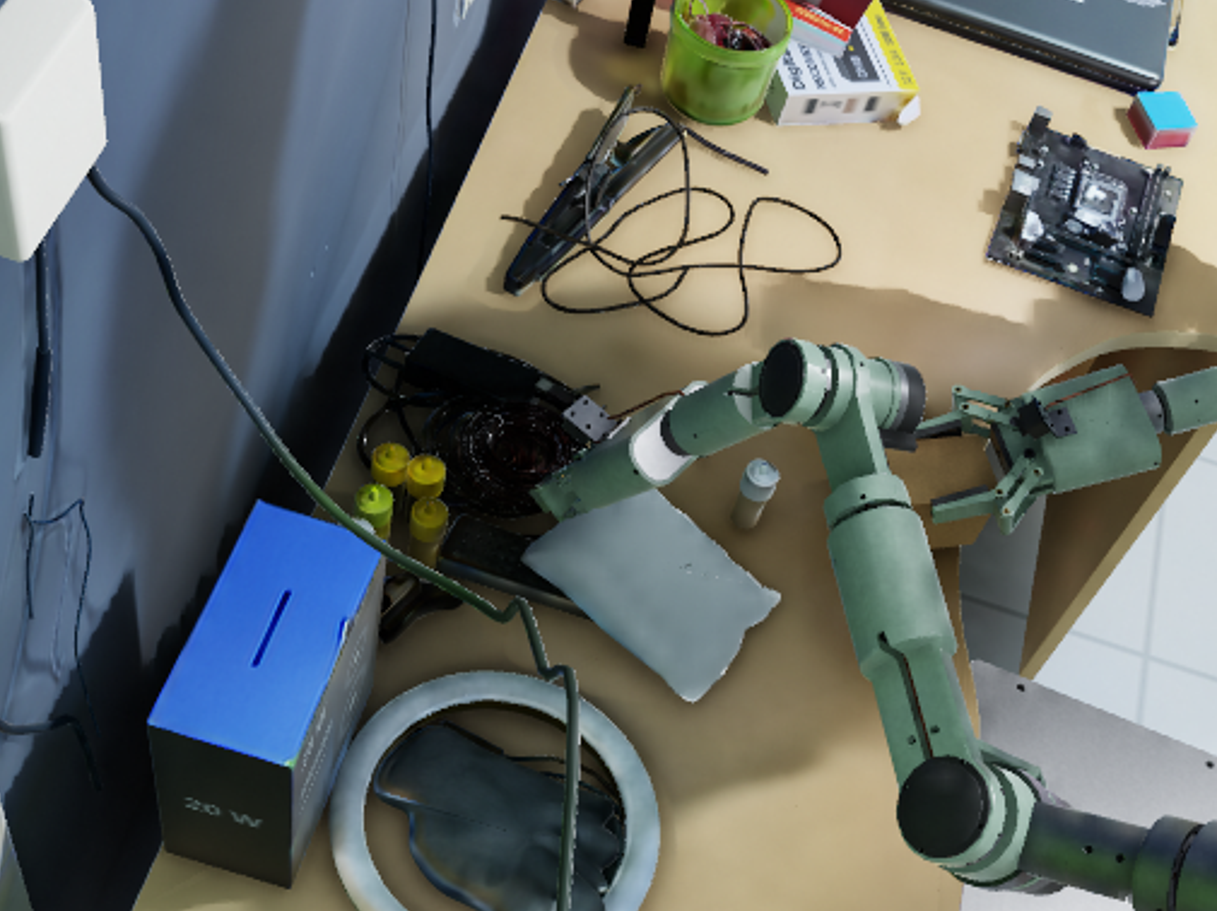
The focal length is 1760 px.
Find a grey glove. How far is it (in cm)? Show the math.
Position in the image: (516, 808)
Edges: (443, 893), (510, 759)
Size in pixels = sqrt((510 - 443)**2 + (893 - 759)**2) = 150 px
Real size ~ 11.8 cm
Depth = focal length * real size / size in pixels = 1760 * 11.8 / 150 = 138.5 cm
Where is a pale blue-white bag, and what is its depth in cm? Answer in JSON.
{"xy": [647, 582], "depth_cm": 146.3}
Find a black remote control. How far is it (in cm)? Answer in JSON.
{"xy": [492, 553], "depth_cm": 146.3}
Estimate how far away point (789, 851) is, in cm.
138.9
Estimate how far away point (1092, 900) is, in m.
1.852
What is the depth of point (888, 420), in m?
1.186
